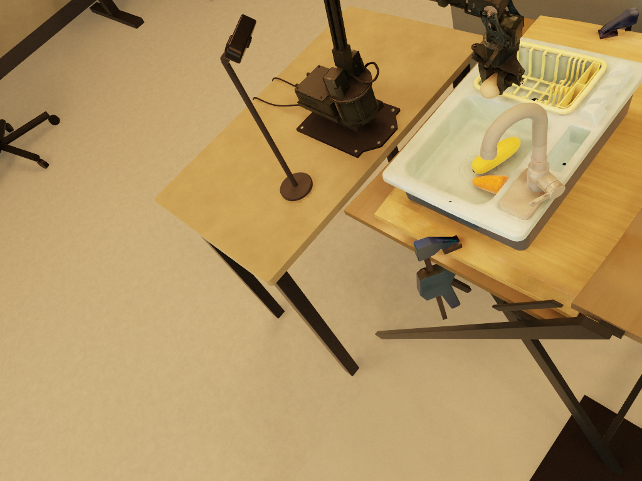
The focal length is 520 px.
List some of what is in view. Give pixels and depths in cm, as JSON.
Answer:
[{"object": "grey toy faucet", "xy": [540, 117], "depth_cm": 64.6}, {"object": "yellow dish rack", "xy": [563, 107], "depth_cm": 83.2}]

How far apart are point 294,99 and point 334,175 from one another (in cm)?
30.5

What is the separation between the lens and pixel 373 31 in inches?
53.92

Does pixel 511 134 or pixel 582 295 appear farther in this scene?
pixel 511 134

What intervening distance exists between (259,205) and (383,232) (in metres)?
0.334

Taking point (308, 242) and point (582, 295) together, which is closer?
point (582, 295)

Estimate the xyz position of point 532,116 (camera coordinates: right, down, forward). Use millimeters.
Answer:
(262, -154, 639)

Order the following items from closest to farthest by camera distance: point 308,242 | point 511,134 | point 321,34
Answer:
point 511,134
point 308,242
point 321,34

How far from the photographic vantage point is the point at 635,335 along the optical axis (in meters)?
0.624

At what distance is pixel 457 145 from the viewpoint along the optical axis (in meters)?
0.944

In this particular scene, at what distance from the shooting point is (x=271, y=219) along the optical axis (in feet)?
3.669

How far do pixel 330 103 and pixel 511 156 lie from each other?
41.1 cm

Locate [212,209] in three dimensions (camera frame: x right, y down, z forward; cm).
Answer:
(-25.1, -7.2, 119.4)

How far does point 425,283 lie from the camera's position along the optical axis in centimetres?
91.0

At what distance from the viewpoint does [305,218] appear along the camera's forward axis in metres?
1.088

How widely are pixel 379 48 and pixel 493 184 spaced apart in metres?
0.641

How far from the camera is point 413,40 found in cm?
129.5

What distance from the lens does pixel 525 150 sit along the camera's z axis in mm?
890
